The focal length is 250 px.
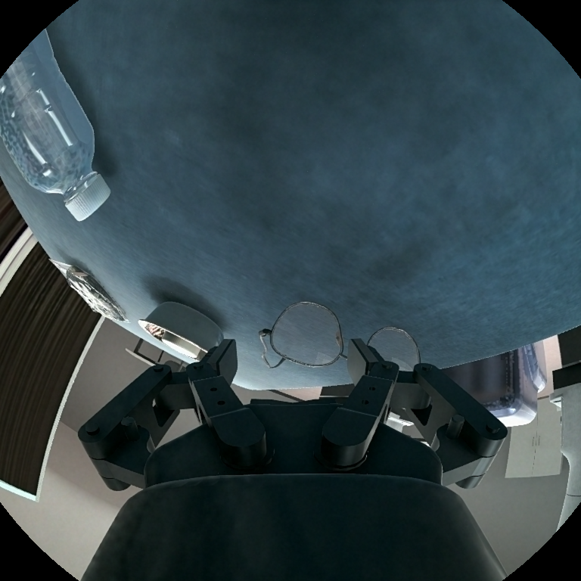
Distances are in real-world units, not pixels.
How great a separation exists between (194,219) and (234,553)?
16.7cm

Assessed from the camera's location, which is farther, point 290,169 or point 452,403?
point 290,169

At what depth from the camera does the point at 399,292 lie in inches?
5.96

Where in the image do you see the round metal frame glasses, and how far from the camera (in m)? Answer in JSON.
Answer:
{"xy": [299, 337], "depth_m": 0.173}

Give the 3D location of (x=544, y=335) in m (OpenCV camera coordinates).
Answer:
(0.213, 0.038, 0.127)

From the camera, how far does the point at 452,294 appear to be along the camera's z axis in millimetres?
135

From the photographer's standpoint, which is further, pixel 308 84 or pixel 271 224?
pixel 271 224

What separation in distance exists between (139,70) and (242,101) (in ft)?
0.19

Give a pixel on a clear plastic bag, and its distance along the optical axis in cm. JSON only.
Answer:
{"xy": [104, 307], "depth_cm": 44.4}

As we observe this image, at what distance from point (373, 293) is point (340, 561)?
6.26 inches

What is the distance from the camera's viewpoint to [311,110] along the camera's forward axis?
0.08m

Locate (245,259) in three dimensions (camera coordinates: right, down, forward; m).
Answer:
(-0.032, -0.022, 0.173)

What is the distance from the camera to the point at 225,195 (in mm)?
128

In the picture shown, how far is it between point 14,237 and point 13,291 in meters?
0.54

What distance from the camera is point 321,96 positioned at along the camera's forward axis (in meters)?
0.07

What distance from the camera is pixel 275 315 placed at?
0.24 meters

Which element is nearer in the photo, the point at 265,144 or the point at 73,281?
the point at 265,144

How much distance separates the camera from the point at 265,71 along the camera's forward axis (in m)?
0.07

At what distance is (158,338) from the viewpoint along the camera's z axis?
1.093ft
